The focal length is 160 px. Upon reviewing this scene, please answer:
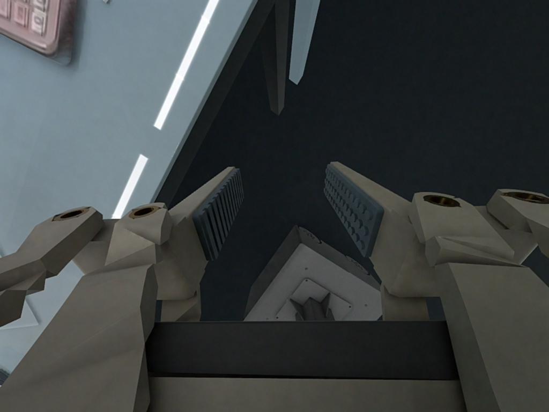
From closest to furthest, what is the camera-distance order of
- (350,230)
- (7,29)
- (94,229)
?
(94,229) → (350,230) → (7,29)

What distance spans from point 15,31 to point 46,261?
0.934 ft

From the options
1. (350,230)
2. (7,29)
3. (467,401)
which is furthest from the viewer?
(7,29)

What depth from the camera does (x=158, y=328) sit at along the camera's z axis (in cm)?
2.1

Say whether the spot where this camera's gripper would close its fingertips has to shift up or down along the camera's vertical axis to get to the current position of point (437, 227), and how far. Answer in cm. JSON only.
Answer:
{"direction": "down", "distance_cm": 2.0}

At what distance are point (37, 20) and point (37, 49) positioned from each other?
0.075 feet

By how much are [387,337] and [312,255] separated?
718 mm

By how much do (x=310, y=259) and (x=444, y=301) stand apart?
72.4cm

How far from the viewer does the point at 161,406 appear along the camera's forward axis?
0.01 m

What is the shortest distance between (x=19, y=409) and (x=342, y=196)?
0.08 meters

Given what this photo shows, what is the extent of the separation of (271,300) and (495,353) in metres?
0.84

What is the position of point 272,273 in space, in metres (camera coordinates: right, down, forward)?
(-0.012, 0.326, 0.789)

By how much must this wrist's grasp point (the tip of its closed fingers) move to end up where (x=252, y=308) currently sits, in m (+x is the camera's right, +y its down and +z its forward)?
(-0.109, 0.491, 0.657)

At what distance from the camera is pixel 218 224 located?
0.201ft

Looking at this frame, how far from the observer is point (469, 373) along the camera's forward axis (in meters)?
0.01

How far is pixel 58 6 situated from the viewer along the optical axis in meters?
0.14

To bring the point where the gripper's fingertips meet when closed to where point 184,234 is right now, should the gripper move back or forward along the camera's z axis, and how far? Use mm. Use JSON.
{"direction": "back", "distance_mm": 57}

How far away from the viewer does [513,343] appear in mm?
14

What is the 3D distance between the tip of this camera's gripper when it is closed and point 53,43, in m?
0.25

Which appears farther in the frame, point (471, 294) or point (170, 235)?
point (170, 235)

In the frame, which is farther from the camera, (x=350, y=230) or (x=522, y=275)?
(x=350, y=230)

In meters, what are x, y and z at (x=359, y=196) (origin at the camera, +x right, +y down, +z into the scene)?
(0.030, -0.003, 0.057)

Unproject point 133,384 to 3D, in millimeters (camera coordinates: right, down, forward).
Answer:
(-12, 15, 14)

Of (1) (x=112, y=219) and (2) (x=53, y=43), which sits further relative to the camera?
(2) (x=53, y=43)

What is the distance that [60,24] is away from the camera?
14.6cm

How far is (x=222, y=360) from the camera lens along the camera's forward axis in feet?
0.06

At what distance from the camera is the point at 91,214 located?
39mm
